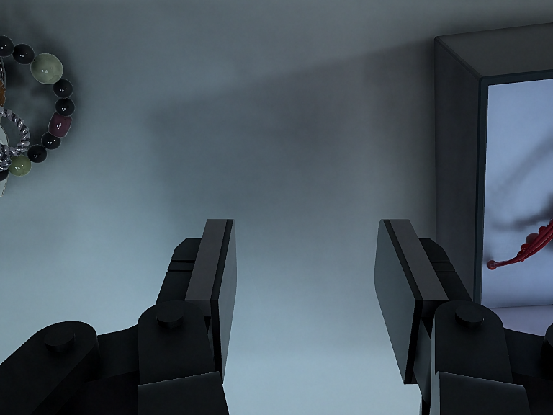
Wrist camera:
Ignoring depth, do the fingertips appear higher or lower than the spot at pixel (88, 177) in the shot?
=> Lower
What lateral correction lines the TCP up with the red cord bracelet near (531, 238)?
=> Right: 86 mm
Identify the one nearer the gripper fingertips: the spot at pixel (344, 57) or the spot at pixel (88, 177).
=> The spot at pixel (344, 57)
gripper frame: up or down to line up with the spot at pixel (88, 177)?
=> Down
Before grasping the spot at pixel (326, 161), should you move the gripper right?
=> Yep
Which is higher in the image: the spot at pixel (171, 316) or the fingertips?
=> The fingertips
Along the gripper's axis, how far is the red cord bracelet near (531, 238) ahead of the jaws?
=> 56 mm
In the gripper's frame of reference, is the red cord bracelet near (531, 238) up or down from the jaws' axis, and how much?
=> Down: 26 mm
